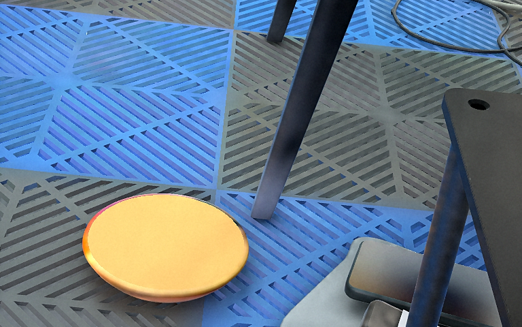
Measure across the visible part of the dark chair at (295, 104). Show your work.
Real span ≈ 3.0 cm
Edge pixels: (285, 100), (313, 112)
Span in pixels = √((313 - 285)² + (112 - 100)²) = 30 px
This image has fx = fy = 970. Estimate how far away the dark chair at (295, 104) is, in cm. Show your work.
Distance from the camera = focal length × real span / span in pixels = 970 × 3.0 / 30 = 97.0 cm
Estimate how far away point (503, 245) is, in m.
0.44
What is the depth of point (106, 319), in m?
0.84
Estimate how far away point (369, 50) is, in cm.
135.3
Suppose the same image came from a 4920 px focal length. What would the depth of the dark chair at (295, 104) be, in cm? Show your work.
Distance from the camera = focal length × real span / span in pixels = 4920 × 3.0 / 30 = 492.0 cm
